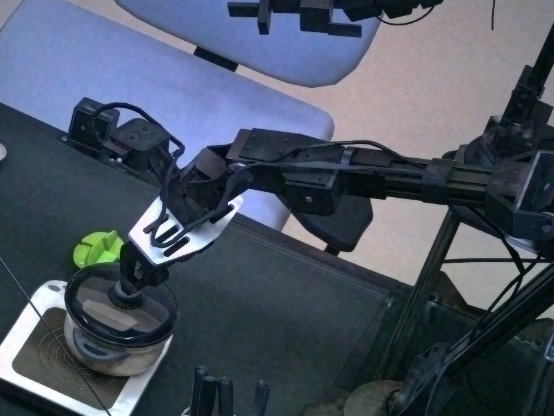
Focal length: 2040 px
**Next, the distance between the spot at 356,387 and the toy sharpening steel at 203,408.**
About 0.34 m.

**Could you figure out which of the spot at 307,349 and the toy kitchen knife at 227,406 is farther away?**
The spot at 307,349.

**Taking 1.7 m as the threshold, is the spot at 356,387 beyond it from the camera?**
Yes.

